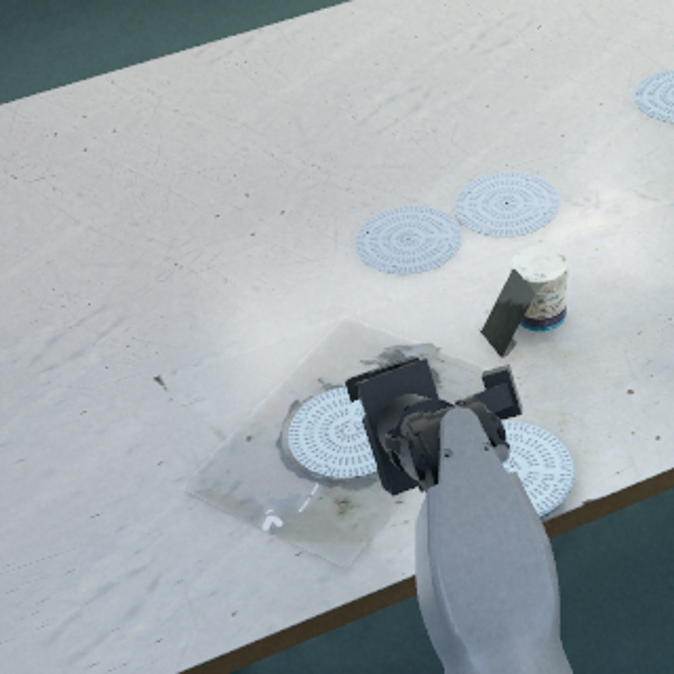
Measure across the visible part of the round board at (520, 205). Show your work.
True size: about 12.7 cm
Endpoints: (454, 205), (559, 205)
Apparent size = 559 - 454 = 105 px
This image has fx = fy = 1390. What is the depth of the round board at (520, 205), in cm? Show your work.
Depth = focal length * true size / apparent size = 1390 * 12.7 / 105 = 168.1 cm
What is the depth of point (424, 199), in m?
1.71
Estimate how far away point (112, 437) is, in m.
1.45
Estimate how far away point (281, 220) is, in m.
1.70
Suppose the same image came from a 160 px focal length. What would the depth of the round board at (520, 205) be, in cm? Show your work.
Depth = focal length * true size / apparent size = 160 * 12.7 / 105 = 19.4 cm
